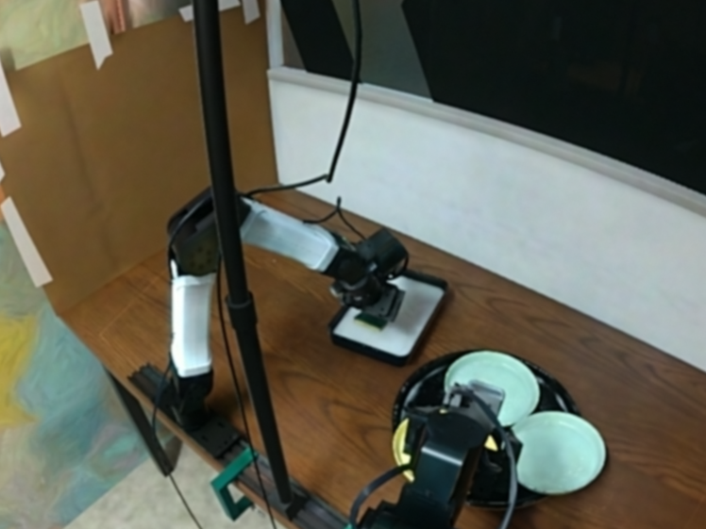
Distance, the surface at column 595, row 450 to the surface at column 645, row 460? (in centimeters) Just the number.
=> 12
Distance, the surface at column 538, row 249 to the pale green plate at column 573, row 460? (in centimeters) Just the number.
=> 52
Distance, the surface at column 606, row 60 to the surface at column 631, row 97? (in centimeters) Just the number.
=> 9
Distance, the surface at column 645, row 10 to the surface at column 293, row 89? (in centimeters) Just the number.
=> 95
